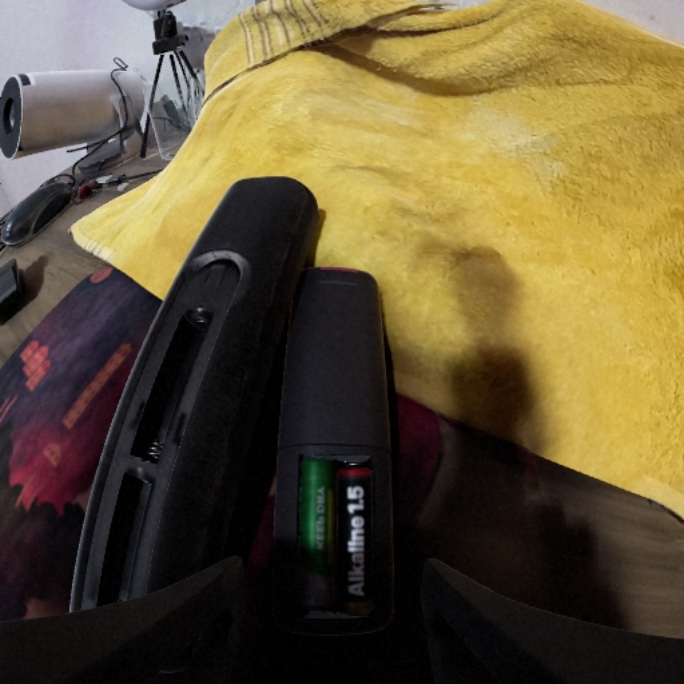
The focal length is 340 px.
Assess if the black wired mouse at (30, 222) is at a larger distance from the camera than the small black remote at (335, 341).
yes
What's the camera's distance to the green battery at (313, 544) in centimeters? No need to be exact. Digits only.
8
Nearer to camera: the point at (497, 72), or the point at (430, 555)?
point at (430, 555)
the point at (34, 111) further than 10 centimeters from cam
yes
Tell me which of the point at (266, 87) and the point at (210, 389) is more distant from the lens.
point at (266, 87)
